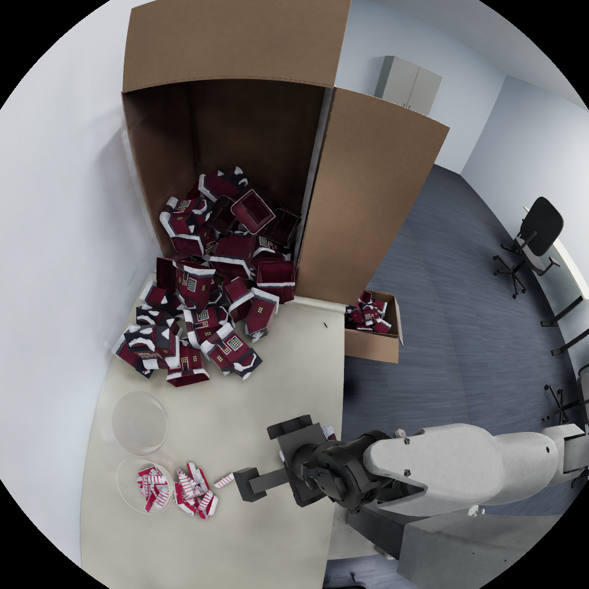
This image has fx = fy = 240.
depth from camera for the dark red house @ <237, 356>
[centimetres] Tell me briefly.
50.7 centimeters.
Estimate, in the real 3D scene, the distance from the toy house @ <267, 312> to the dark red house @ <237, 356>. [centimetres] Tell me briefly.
Just about 12.1 centimeters.
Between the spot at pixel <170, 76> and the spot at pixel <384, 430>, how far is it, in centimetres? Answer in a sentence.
They're about 158.0 centimeters apart.
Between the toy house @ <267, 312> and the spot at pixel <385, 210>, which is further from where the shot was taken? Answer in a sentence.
It's the toy house @ <267, 312>.
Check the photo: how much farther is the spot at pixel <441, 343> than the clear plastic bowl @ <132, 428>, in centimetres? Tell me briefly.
Around 109.1 centimeters, I think.
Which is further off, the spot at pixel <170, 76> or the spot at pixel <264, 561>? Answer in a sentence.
The spot at pixel <264, 561> is further.
